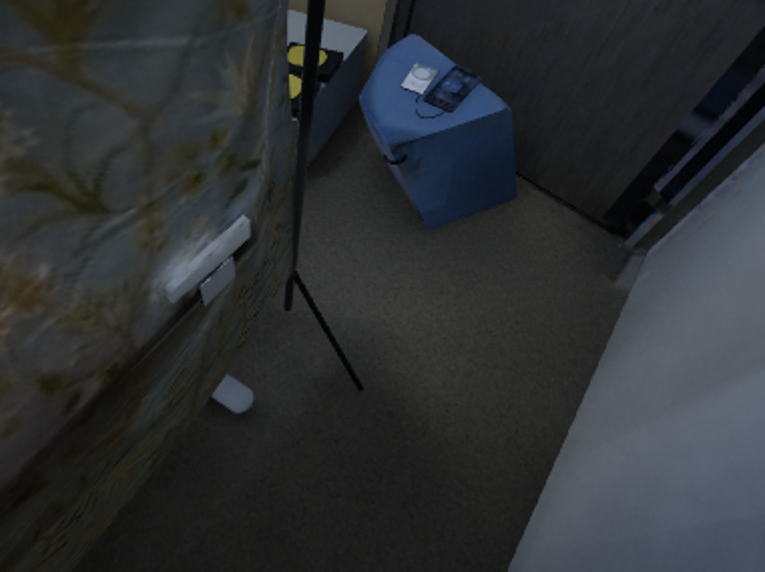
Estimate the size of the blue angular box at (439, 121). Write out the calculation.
Physical size ~ 63.5 cm
Endpoints: (392, 46), (492, 206)
Apparent size = sqrt((492 - 392)**2 + (206 - 46)**2) = 189 px
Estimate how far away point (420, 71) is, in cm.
165.7
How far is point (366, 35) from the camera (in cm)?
191.2
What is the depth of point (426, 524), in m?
1.432
